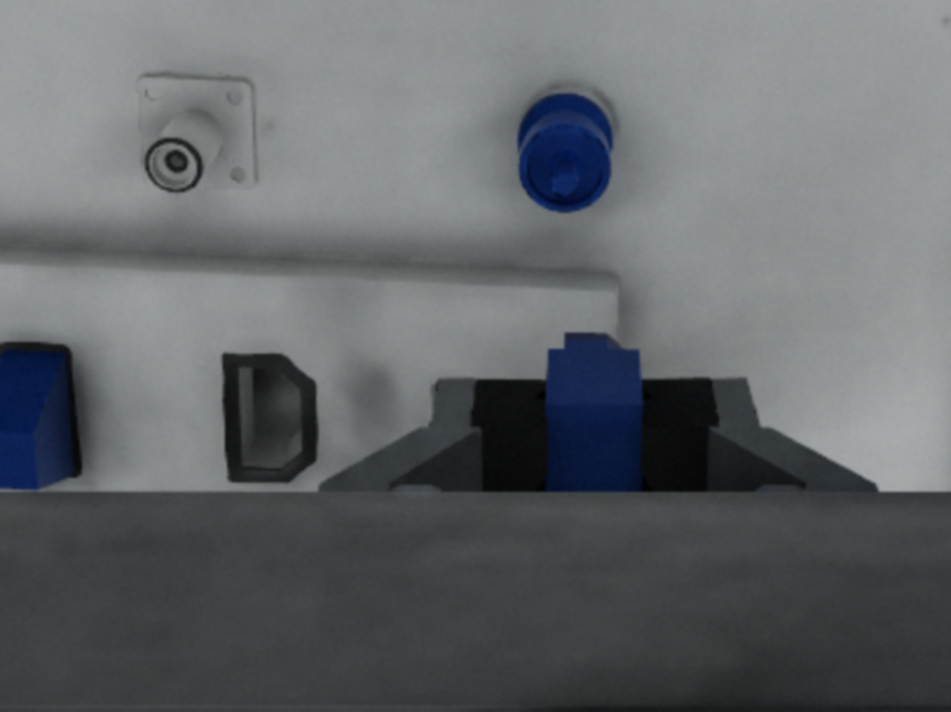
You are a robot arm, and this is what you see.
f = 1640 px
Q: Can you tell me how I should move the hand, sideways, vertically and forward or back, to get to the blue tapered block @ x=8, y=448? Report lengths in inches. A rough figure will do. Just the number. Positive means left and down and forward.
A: 3, 1, 1
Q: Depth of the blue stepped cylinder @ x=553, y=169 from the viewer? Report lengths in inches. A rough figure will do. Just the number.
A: 9
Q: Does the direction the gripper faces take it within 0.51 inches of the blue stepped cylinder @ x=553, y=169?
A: no
